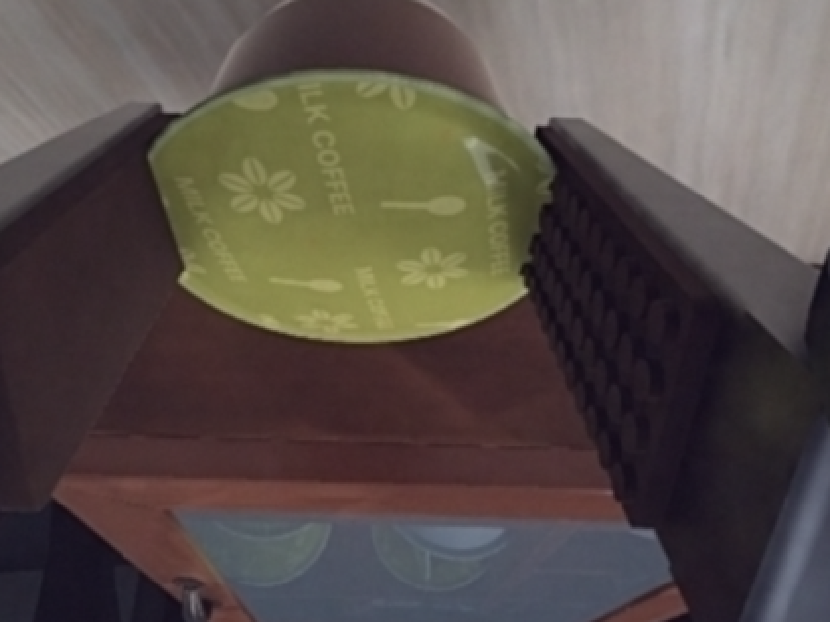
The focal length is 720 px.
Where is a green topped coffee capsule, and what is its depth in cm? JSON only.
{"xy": [376, 186], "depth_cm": 8.0}
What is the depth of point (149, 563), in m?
0.21
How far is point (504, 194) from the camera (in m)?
0.08
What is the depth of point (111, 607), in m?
0.62
